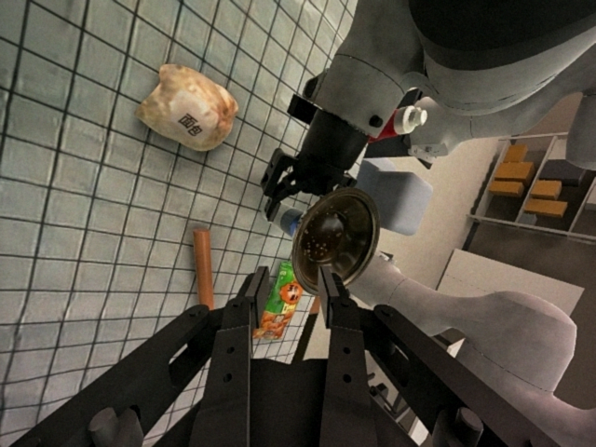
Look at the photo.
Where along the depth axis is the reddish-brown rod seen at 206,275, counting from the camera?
It's roughly 32.5 cm from the lens.
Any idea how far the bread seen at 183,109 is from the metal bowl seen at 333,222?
approx 25.1 cm
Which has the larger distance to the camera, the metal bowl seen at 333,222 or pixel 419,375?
The metal bowl seen at 333,222 is further away.
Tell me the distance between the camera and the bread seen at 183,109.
Maybe 24.2 cm.
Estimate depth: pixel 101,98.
The camera is 22.8 cm from pixel 101,98.
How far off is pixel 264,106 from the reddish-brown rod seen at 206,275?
Roughly 31.9 cm.
